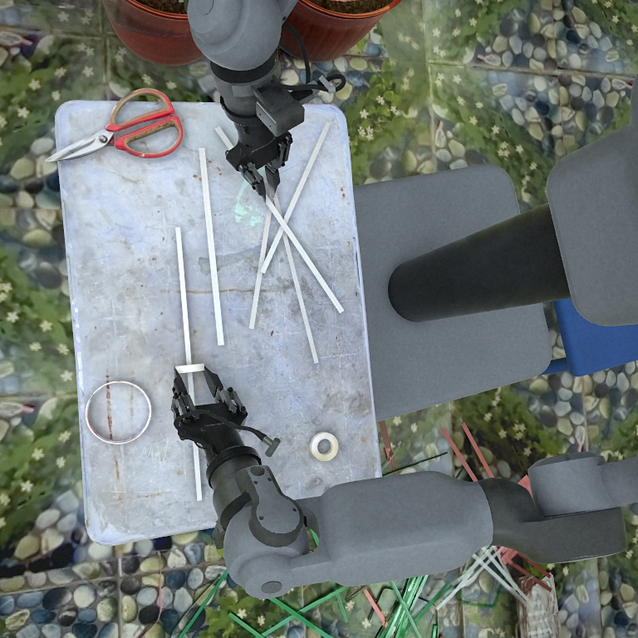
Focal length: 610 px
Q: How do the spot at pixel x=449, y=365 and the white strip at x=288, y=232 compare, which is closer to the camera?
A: the white strip at x=288, y=232
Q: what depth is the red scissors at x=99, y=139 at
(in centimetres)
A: 87cm
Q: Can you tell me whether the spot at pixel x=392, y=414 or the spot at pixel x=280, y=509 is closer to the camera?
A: the spot at pixel x=280, y=509
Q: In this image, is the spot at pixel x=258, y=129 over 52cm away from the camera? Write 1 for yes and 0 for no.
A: 1
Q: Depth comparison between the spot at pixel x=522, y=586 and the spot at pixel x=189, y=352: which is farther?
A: the spot at pixel x=522, y=586
